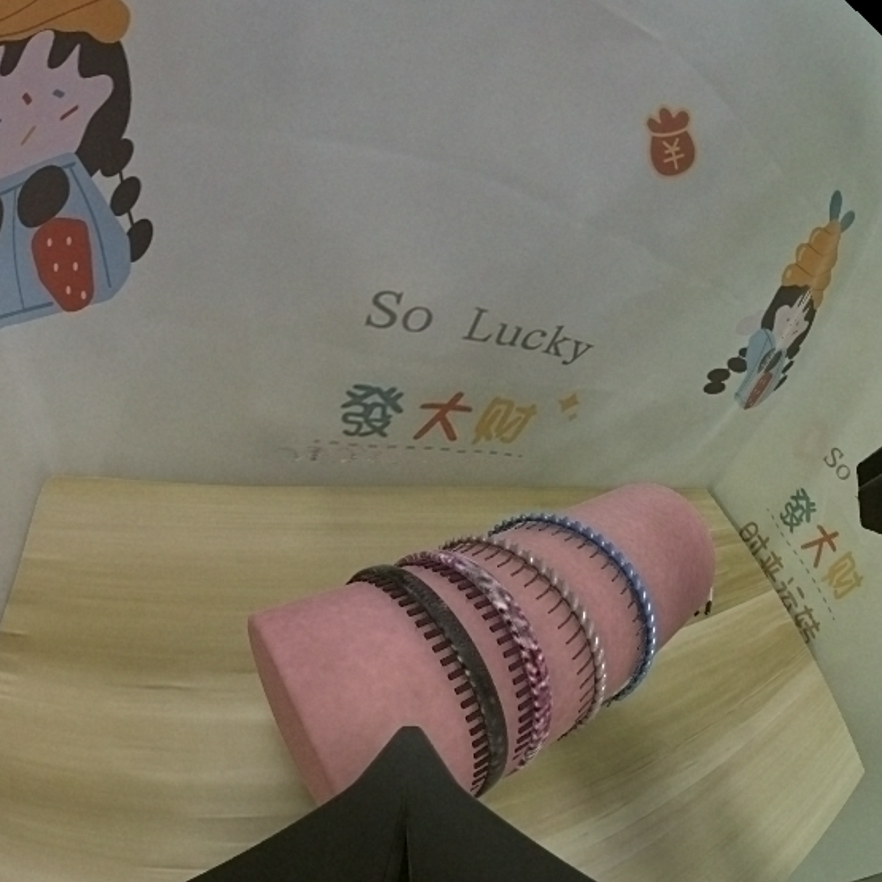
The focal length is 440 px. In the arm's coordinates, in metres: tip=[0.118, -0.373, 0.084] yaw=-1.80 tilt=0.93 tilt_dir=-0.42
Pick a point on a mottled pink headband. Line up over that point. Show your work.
Mottled pink headband: pixel (475, 572)
Where the gripper would land: (373, 776)
Error right in the picture ≈ 0.035 m
Error up in the picture ≈ 0.080 m
Picture right, in the arm's axes = (cos(yaw), sin(yaw)) = (cos(-1.80), sin(-1.80)) = (-0.227, -0.974)
Picture up, in the arm's axes = (-sin(yaw), cos(yaw)) = (0.974, -0.227)
Move = error right · picture right + error up · picture up = 0.035 · (-0.227, -0.974) + 0.080 · (0.974, -0.227) = (0.070, -0.052) m
Target = tip + move = (0.118, -0.373) + (0.070, -0.052) = (0.188, -0.425) m
Distance to move = √(0.070² + (-0.052)²) = 0.087 m
Already lined up (within 0.02 m)? 0.087 ≥ 0.02, so no
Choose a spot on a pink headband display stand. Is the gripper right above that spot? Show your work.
Pink headband display stand: pixel (358, 652)
Where the gripper would land: (373, 776)
Error right in the picture ≈ -0.009 m
Error up in the picture ≈ 0.041 m
Picture right, in the arm's axes = (cos(yaw), sin(yaw)) = (cos(-1.80), sin(-1.80)) = (-0.227, -0.974)
Picture up, in the arm's axes = (-sin(yaw), cos(yaw)) = (0.974, -0.227)
Move = error right · picture right + error up · picture up = -0.009 · (-0.227, -0.974) + 0.041 · (0.974, -0.227) = (0.042, -0.001) m
Target = tip + move = (0.118, -0.373) + (0.042, -0.001) = (0.160, -0.374) m
Distance to move = √(0.042² + (-0.001)²) = 0.042 m
Lined up (within 0.02 m)? 0.042 ≥ 0.02, so no
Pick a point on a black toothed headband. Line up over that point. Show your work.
Black toothed headband: pixel (499, 728)
Where the gripper would land: (373, 776)
Error right in the picture ≈ 0.044 m
Error up in the picture ≈ 0.018 m
Picture right, in the arm's axes = (cos(yaw), sin(yaw)) = (cos(-1.80), sin(-1.80)) = (-0.227, -0.974)
Picture up, in the arm's axes = (-sin(yaw), cos(yaw)) = (0.974, -0.227)
Move = error right · picture right + error up · picture up = 0.044 · (-0.227, -0.974) + 0.018 · (0.974, -0.227) = (0.008, -0.047) m
Target = tip + move = (0.118, -0.373) + (0.008, -0.047) = (0.126, -0.420) m
Distance to move = √(0.008² + (-0.047)²) = 0.048 m
Already lined up (within 0.02 m)? 0.048 ≥ 0.02, so no
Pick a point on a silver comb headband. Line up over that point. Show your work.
Silver comb headband: pixel (582, 609)
Where the gripper would land: (373, 776)
Error right in the picture ≈ 0.083 m
Error up in the picture ≈ 0.068 m
Picture right, in the arm's axes = (cos(yaw), sin(yaw)) = (cos(-1.80), sin(-1.80)) = (-0.227, -0.974)
Picture up, in the arm's axes = (-sin(yaw), cos(yaw)) = (0.974, -0.227)
Move = error right · picture right + error up · picture up = 0.083 · (-0.227, -0.974) + 0.068 · (0.974, -0.227) = (0.047, -0.096) m
Target = tip + move = (0.118, -0.373) + (0.047, -0.096) = (0.165, -0.469) m
Distance to move = √(0.047² + (-0.096)²) = 0.107 m
Already lined up (within 0.02 m)? 0.107 ≥ 0.02, so no
